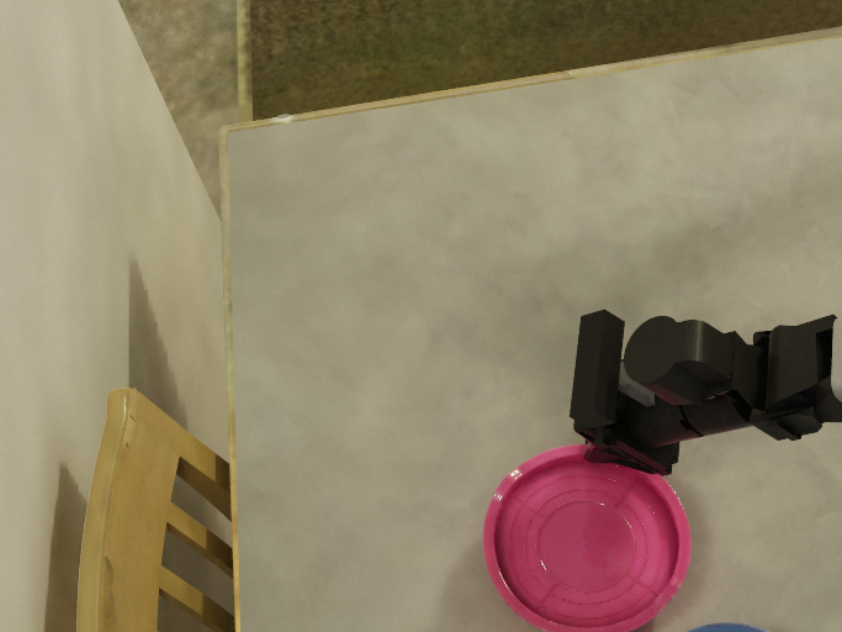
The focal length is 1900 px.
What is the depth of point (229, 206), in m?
1.953
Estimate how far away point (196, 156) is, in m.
2.928
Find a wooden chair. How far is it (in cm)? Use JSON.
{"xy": [112, 517], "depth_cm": 166.2}
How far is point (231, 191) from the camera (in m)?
1.962
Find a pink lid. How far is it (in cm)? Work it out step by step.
Position in the image: (561, 557)
Opposite edges: (489, 506), (680, 585)
Size in the image = sqrt((680 - 489)^2 + (585 - 506)^2) = 207 px
Actual size ≈ 17.5 cm
Distance from the camera = focal length * actual size / size in the image = 1900 * 17.5 / 207 = 160.6 cm
